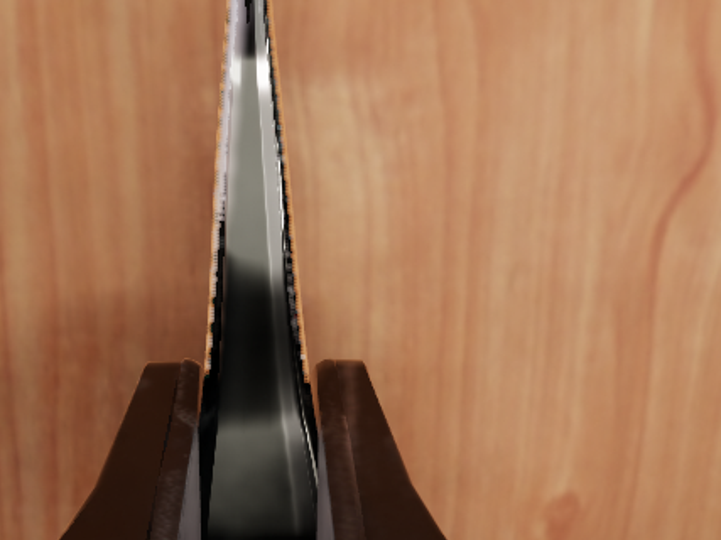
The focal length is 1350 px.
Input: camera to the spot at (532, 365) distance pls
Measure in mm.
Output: About 188 millimeters from the camera.
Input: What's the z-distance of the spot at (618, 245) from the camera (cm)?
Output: 18.0 centimeters.
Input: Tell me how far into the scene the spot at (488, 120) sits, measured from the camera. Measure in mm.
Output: 172 millimeters from the camera.
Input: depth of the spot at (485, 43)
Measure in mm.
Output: Depth: 167 millimeters.
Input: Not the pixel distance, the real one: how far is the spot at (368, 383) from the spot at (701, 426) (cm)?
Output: Approximately 6.2 centimeters.
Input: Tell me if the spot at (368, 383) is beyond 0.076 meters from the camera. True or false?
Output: true
